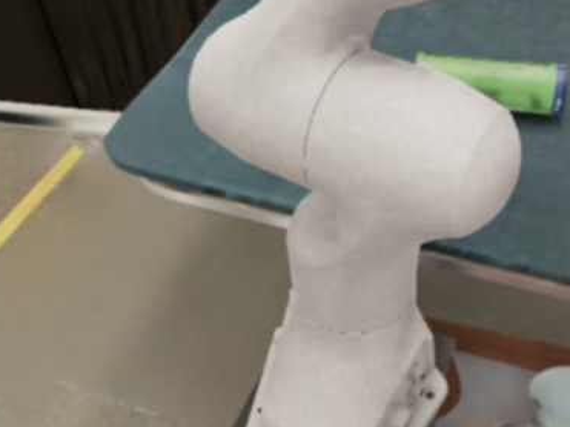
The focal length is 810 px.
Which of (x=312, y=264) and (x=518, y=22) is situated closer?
(x=312, y=264)

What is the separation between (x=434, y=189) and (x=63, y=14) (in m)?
1.59

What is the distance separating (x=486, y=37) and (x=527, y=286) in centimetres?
43.5

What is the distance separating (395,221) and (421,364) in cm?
27.7

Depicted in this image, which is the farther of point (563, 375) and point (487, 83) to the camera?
point (563, 375)

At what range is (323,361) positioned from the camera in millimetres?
720

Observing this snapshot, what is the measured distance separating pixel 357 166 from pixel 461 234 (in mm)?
84

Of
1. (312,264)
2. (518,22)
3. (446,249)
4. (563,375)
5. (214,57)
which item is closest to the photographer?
(214,57)

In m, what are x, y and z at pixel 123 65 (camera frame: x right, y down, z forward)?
(-0.390, -0.360, 1.988)

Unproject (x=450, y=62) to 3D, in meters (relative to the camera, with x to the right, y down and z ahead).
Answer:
(0.219, -0.200, 1.062)

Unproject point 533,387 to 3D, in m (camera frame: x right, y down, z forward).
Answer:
(0.342, 0.240, 1.112)

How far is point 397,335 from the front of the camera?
715 mm

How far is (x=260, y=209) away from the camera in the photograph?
1040 mm

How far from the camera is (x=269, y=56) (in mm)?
546

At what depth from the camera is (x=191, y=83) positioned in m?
0.60

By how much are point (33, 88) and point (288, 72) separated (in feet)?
5.66

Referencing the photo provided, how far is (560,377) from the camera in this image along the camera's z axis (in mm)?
1124

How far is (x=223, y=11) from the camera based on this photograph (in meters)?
1.30

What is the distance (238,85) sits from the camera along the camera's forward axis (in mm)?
565

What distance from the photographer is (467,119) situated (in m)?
0.51

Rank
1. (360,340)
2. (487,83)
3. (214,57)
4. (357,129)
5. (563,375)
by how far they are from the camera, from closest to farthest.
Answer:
(357,129) → (214,57) → (360,340) → (487,83) → (563,375)

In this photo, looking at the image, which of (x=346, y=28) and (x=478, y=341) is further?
(x=478, y=341)

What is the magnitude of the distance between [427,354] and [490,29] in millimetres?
622
